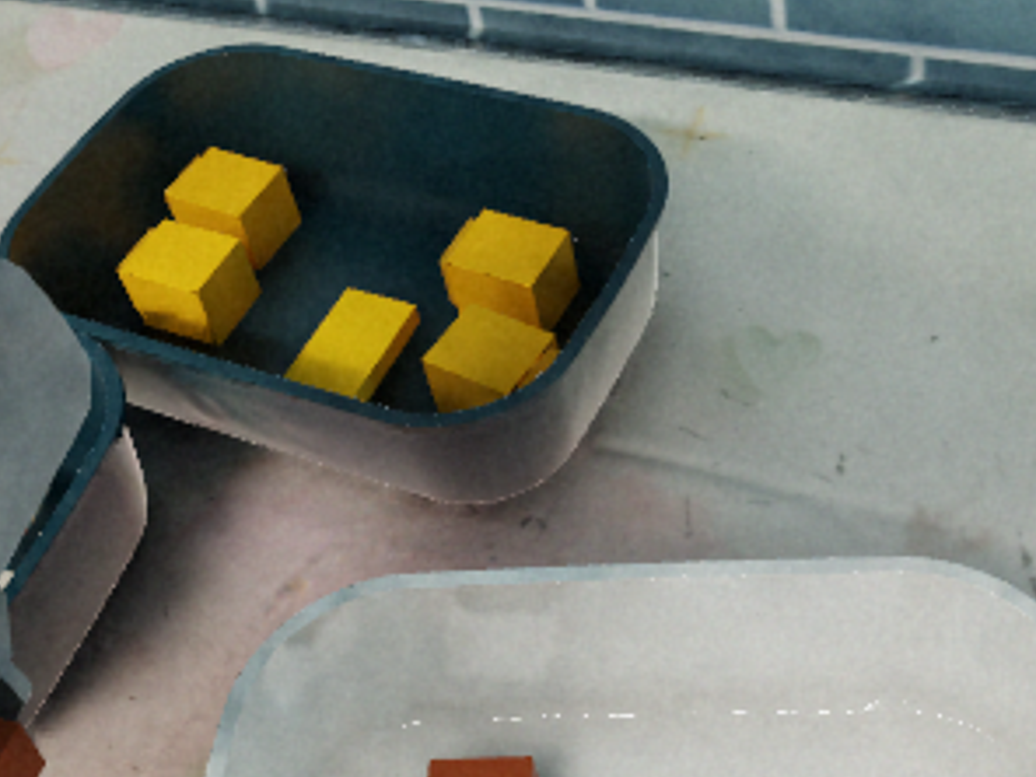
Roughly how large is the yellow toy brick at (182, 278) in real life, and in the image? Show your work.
Physical span ≈ 5.5 cm
Edges: (122, 261), (255, 300)
Apparent span = √((255 − 122)² + (300 − 261)²) = 139 px
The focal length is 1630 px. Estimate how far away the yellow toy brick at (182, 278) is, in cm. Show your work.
Distance = focal length × physical span / apparent span = 1630 × 5.5 / 139 = 64.5 cm
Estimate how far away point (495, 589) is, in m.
0.482
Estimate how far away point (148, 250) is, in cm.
65.4
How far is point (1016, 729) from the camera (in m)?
0.483
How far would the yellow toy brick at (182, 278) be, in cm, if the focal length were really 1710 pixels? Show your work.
Distance = focal length × physical span / apparent span = 1710 × 5.5 / 139 = 67.7 cm
